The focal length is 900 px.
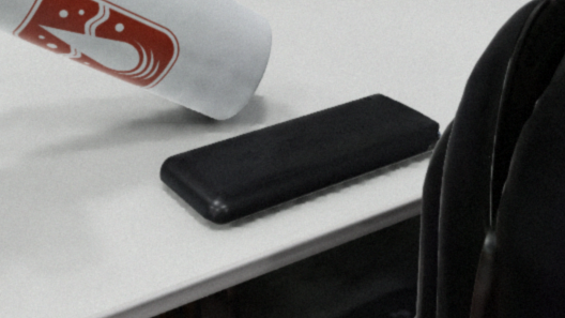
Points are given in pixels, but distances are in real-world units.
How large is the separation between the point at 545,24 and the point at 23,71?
0.565m

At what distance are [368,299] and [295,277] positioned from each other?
15.6cm

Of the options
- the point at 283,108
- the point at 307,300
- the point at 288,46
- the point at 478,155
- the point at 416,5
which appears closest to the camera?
the point at 478,155

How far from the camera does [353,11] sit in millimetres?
946

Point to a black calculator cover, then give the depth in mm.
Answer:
(271, 155), 613 mm

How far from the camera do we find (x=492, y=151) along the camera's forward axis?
37.8 cm

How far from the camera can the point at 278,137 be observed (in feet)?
2.092

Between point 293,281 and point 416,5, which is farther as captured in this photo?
point 293,281

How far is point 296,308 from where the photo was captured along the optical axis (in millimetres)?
1681

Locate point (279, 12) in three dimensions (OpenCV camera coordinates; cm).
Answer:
(-0.3, -15.5, 95.2)

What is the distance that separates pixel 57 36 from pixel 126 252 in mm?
165

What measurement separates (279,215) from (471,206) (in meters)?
0.204

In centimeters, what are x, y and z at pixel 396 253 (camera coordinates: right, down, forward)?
(23.3, 19.2, 183.4)

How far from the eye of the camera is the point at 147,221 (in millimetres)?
581

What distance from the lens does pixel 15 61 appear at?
2.784 ft

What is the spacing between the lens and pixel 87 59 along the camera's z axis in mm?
638

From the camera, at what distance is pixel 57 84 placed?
0.795 meters

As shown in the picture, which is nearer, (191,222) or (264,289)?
(191,222)
